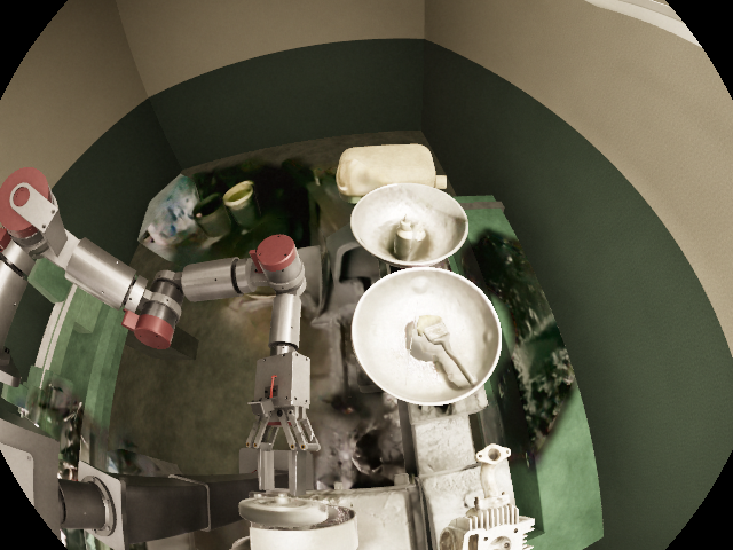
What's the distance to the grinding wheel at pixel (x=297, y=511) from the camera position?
about 248 millimetres
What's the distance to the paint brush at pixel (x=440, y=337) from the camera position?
about 592 millimetres
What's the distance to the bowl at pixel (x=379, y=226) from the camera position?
about 834 millimetres
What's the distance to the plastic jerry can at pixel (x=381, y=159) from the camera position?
about 850 millimetres
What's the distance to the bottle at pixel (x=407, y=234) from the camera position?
about 695 millimetres
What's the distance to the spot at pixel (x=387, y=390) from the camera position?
about 478 millimetres
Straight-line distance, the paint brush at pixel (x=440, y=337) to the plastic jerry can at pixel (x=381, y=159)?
about 582 millimetres
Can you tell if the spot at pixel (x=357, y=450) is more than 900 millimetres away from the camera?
yes
